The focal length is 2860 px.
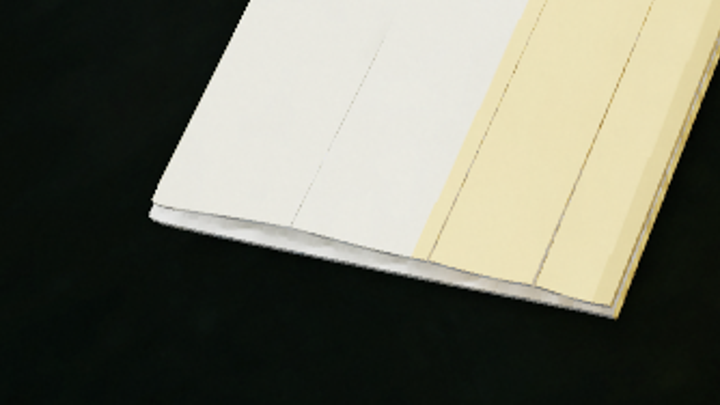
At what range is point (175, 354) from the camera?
0.861 meters

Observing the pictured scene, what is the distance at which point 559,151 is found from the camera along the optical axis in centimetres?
86.2

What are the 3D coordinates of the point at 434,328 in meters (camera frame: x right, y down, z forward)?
(0.022, 0.037, 0.846)

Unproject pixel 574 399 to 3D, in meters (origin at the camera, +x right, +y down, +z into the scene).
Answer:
(0.061, 0.056, 0.823)

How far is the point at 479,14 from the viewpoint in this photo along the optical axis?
0.899m

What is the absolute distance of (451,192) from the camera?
860 mm

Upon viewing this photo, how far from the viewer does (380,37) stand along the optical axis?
2.955ft

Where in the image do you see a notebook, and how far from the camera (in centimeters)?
(384, 106), 88.5 centimeters

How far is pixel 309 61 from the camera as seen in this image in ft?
2.961

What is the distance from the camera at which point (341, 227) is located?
2.825ft

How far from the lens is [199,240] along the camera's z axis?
2.896 feet
